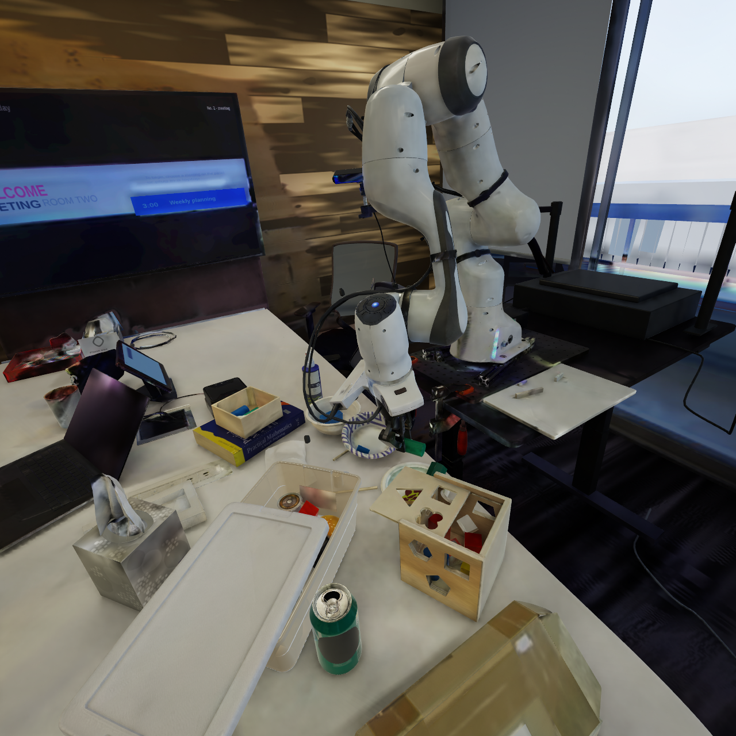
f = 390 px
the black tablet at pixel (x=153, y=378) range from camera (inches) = 48.9
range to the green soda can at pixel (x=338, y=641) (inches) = 20.2
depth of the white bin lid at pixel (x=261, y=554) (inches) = 23.5
